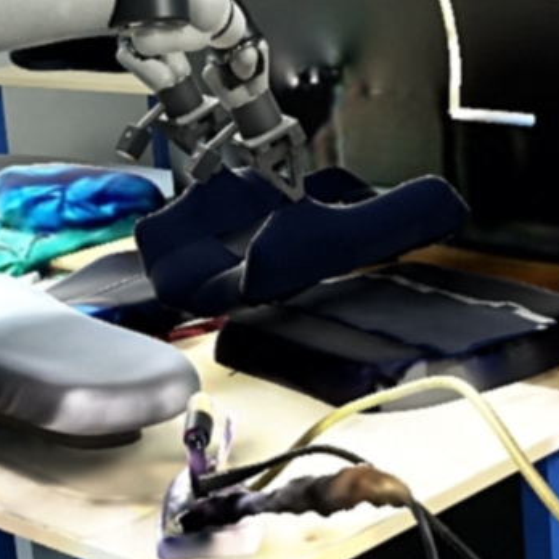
farthest of the point at x=452, y=395 and the point at x=322, y=534: the point at x=452, y=395
nearer of the point at x=5, y=195 and the point at x=310, y=412: the point at x=310, y=412
range to the dark navy fabric at x=376, y=302: 2.4 m
range to the dark navy garment at x=232, y=254: 2.4 m
depth to the point at x=232, y=264: 2.4 m
viewer distance to the point at x=222, y=212: 2.4 m
spatial distance the point at x=5, y=195 to the dark navy fabric at x=376, y=302: 1.2 m
